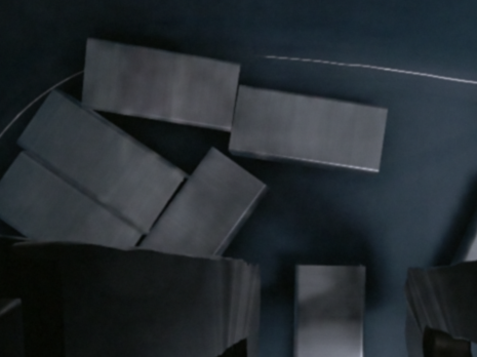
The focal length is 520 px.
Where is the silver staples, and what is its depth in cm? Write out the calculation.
Pixel: (345, 125)
Endpoints: (233, 119), (382, 141)
Apparent size = √((382 − 233)² + (141 − 119)²) = 151 px
Actual size ≈ 2.8 cm
Depth = focal length × actual size ÷ apparent size = 520 × 2.8 ÷ 151 = 9.6 cm
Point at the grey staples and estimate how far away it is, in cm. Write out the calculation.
Pixel: (135, 87)
Endpoints: (84, 72), (235, 97)
Apparent size = √((235 − 84)² + (97 − 72)²) = 153 px
Actual size ≈ 2.8 cm
Depth = focal length × actual size ÷ apparent size = 520 × 2.8 ÷ 153 = 9.5 cm
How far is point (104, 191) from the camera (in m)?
0.097
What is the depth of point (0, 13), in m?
0.088
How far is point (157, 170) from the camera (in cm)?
9.7
